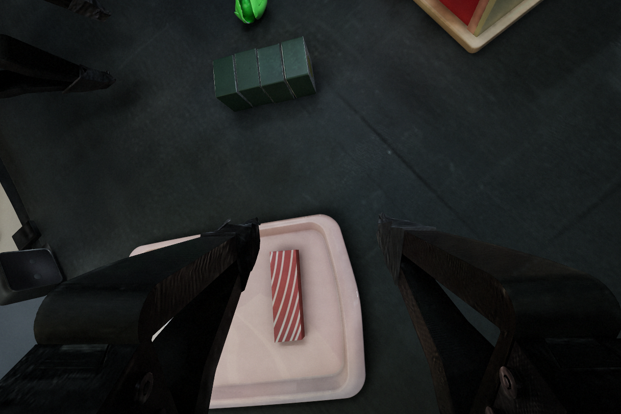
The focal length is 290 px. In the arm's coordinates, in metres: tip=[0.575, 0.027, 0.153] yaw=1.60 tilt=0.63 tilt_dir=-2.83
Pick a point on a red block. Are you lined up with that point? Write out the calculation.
Red block: pixel (286, 308)
Going straight down, the gripper lands at: (345, 229)
Offset right in the image ≈ -0.050 m
Offset up in the image ≈ -0.069 m
Image right, in the arm's axes = (cos(yaw), sin(yaw)) = (cos(1.60), sin(1.60)) = (-0.029, 1.000)
Image up, in the arm's axes = (-sin(yaw), cos(yaw)) = (-1.000, -0.029)
Move = offset right · image right + offset up · image up = -0.050 · (-0.029, 1.000) + (-0.069) · (-1.000, -0.029) = (0.070, -0.048) m
Target = tip + move = (0.575, 0.027) + (0.070, -0.048) = (0.645, -0.021) m
Distance to move = √(0.070² + (-0.048)²) = 0.085 m
Lined up (within 0.02 m)? 0.085 ≥ 0.02, so no
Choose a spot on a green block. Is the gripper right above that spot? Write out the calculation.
Green block: pixel (226, 91)
Going straight down, the gripper lands at: (345, 229)
Offset right in the image ≈ -0.102 m
Offset up in the image ≈ 0.125 m
Image right, in the arm's axes = (cos(yaw), sin(yaw)) = (cos(1.60), sin(1.60)) = (-0.029, 1.000)
Image up, in the arm's axes = (-sin(yaw), cos(yaw)) = (-1.000, -0.029)
Move = offset right · image right + offset up · image up = -0.102 · (-0.029, 1.000) + 0.125 · (-1.000, -0.029) = (-0.122, -0.106) m
Target = tip + move = (0.575, 0.027) + (-0.122, -0.106) = (0.453, -0.079) m
Distance to move = √((-0.122)² + (-0.106)²) = 0.162 m
Lined up (within 0.02 m)? 0.162 ≥ 0.02, so no
